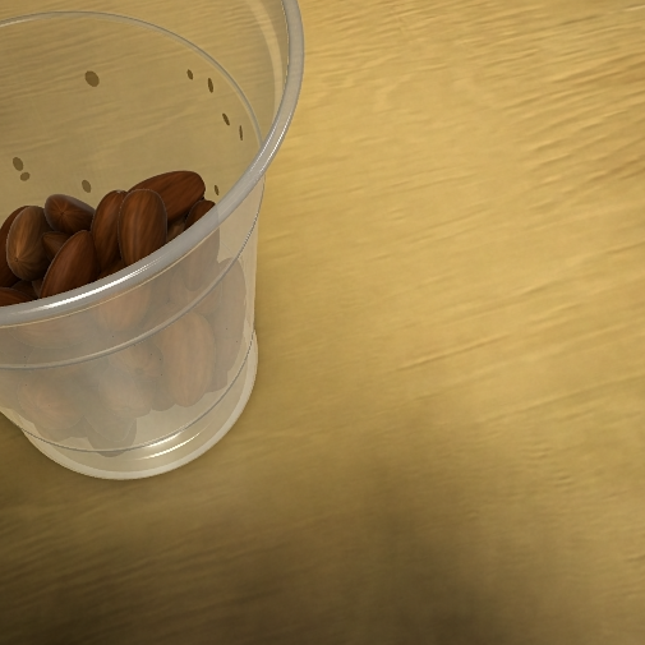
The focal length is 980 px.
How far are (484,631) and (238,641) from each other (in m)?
0.059

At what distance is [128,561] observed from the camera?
24.1 centimetres

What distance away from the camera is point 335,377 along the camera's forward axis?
0.263 meters

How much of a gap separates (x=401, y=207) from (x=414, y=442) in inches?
2.90

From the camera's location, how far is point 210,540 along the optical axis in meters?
0.243

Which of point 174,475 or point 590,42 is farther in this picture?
point 590,42

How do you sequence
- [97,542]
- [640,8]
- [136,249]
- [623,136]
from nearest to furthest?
[136,249], [97,542], [623,136], [640,8]

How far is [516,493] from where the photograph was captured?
24.8 centimetres

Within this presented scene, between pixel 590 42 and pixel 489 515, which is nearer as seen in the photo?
pixel 489 515

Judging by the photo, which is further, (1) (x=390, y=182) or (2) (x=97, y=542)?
(1) (x=390, y=182)

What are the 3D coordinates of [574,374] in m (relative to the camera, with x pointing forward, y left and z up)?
(0.263, -0.068, -0.014)

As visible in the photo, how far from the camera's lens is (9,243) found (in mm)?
220

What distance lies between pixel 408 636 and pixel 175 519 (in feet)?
0.212

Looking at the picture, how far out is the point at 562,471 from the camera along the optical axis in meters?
0.250

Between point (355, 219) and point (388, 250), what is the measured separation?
1.4cm

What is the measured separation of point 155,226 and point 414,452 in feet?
0.293

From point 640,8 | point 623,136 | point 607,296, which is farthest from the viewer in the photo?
point 640,8

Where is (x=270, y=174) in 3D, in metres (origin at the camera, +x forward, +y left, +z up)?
(0.295, 0.016, 0.044)

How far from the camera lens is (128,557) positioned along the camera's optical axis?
0.242m

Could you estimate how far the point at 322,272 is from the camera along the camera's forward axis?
0.914 ft

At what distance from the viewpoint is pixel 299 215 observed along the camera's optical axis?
0.288m

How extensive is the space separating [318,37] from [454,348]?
0.118m

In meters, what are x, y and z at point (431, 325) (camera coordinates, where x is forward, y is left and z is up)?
(0.270, -0.030, -0.001)
